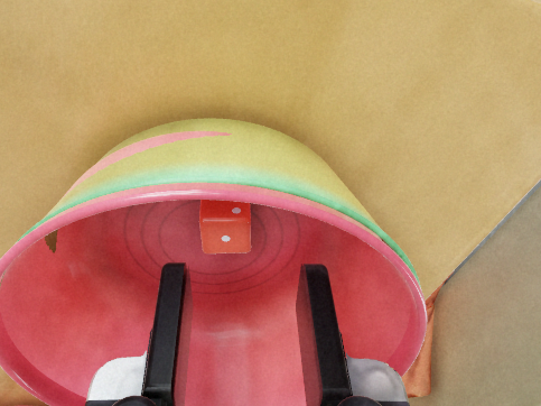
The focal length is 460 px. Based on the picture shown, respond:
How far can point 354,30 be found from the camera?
0.119 m

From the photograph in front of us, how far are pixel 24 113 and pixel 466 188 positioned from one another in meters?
0.143

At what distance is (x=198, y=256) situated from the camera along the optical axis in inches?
6.54

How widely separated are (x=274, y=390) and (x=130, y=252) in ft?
0.249

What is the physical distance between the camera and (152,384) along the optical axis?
9.6 cm

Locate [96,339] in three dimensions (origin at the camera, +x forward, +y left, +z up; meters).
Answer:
(0.164, 0.064, -0.050)

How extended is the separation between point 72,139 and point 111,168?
1.41 inches

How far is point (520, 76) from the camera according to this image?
0.132 meters

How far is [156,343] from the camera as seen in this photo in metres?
0.103

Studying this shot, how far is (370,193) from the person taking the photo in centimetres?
15.8

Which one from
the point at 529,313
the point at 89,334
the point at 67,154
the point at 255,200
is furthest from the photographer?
the point at 529,313

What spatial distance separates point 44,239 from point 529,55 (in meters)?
0.147

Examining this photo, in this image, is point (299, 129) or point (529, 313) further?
point (529, 313)

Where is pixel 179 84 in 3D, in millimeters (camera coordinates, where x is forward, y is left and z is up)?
(125, 25, 33)

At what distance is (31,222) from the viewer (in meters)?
0.157

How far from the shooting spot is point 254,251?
6.55 inches

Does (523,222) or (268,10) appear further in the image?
(523,222)
